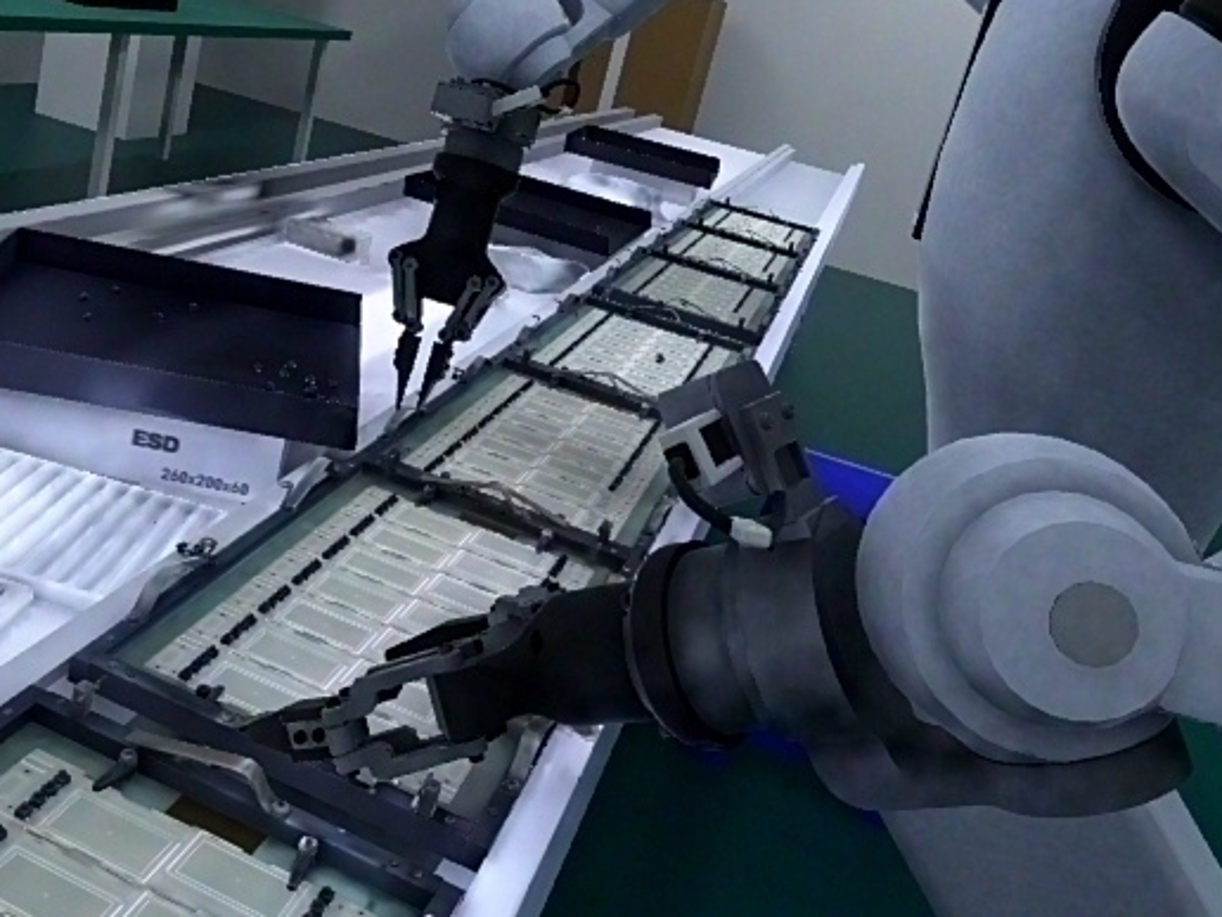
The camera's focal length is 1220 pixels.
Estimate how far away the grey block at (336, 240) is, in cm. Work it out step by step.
True size ≈ 12.9 cm
Endpoints: (286, 224), (368, 251)
Apparent size = √((368 - 286)² + (251 - 224)²) = 86 px
Depth = focal length × true size / apparent size = 1220 × 12.9 / 86 = 183.0 cm
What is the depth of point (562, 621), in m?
0.440
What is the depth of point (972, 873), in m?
0.697
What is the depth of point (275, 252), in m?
1.761
